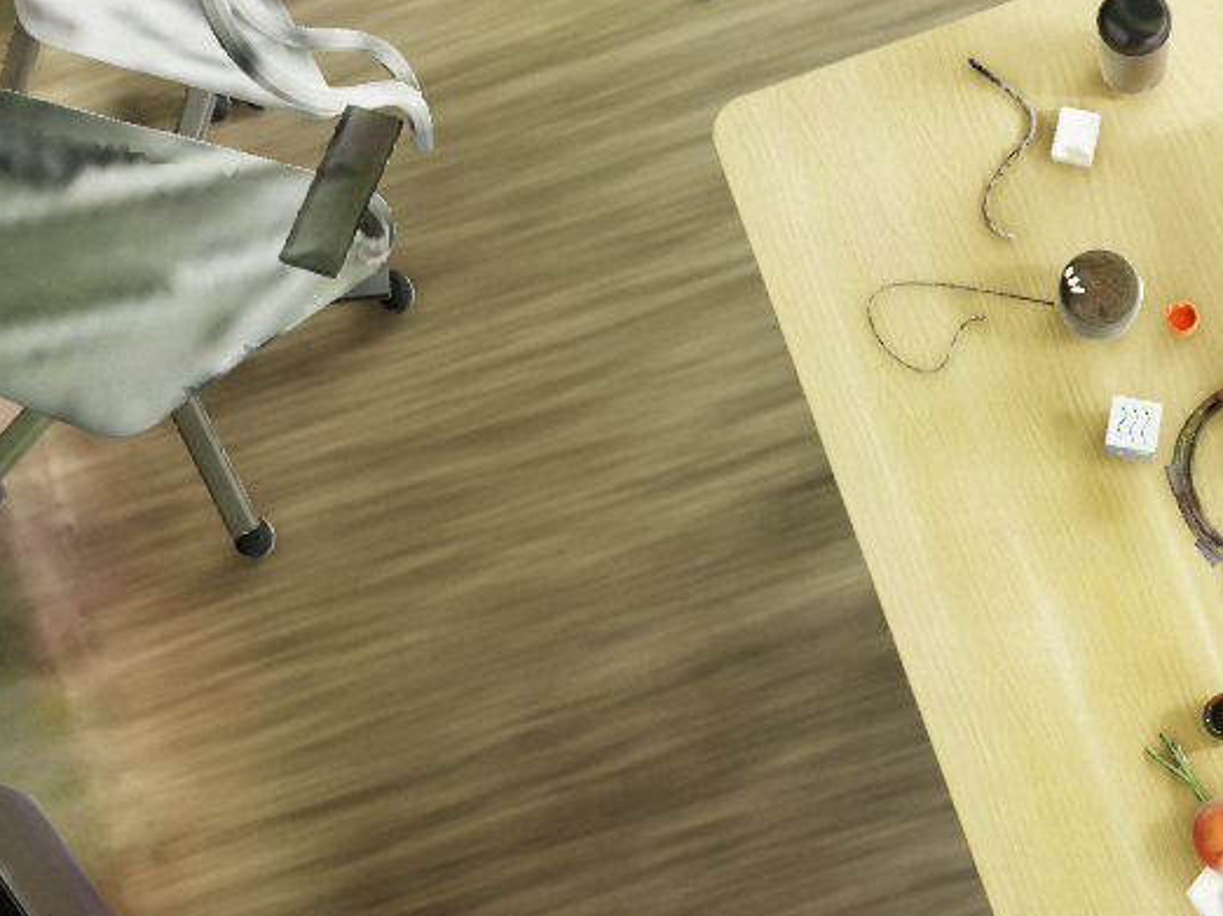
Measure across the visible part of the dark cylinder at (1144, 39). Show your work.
True span ≈ 7.9 cm
Edges: (1099, 39), (1170, 39)
Apparent span = 1170 − 1099 = 71 px
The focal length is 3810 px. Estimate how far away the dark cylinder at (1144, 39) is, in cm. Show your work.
Distance = focal length × true span / apparent span = 3810 × 7.9 / 71 = 423.9 cm
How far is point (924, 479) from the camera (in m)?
4.301
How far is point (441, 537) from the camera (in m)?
5.055
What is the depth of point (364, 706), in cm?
501.2
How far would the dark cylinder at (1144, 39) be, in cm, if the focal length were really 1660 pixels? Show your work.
Distance = focal length × true span / apparent span = 1660 × 7.9 / 71 = 184.7 cm
